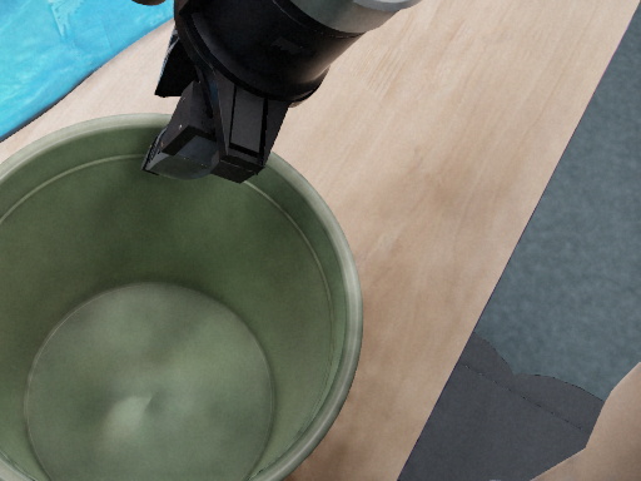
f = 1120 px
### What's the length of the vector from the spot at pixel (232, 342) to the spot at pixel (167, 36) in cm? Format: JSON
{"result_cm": 24.4}

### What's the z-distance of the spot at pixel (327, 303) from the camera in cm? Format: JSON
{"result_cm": 60.4}

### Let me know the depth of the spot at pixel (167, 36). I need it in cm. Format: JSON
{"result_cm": 84.2}

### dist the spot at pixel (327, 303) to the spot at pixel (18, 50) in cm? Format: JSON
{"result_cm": 35.5}

